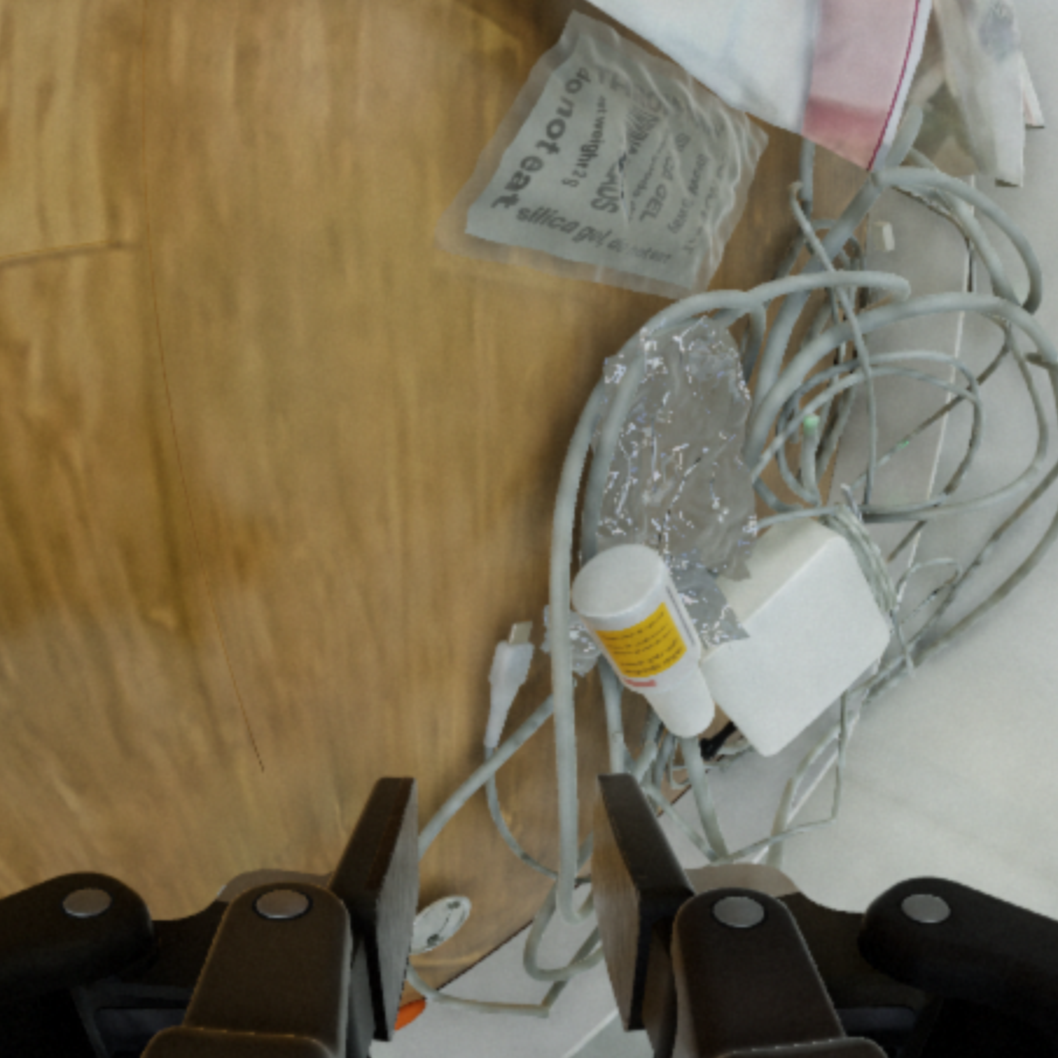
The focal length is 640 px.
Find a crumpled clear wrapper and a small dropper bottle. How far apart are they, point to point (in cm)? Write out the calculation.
Crumpled clear wrapper: pixel (704, 472), depth ≈ 16.6 cm
Small dropper bottle: pixel (655, 615), depth ≈ 15.1 cm
Offset in the image plane ≈ 4.1 cm
Depth offset = 16.6 − 15.1 = 1.5 cm
Distance = √(offset in the image plane² + depth offset²) = √(4.1² + 1.5²) = 4.4 cm
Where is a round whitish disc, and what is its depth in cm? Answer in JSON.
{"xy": [430, 930], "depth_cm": 18.7}
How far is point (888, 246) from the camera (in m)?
0.232
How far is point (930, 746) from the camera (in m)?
0.317
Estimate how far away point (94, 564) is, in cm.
8.9
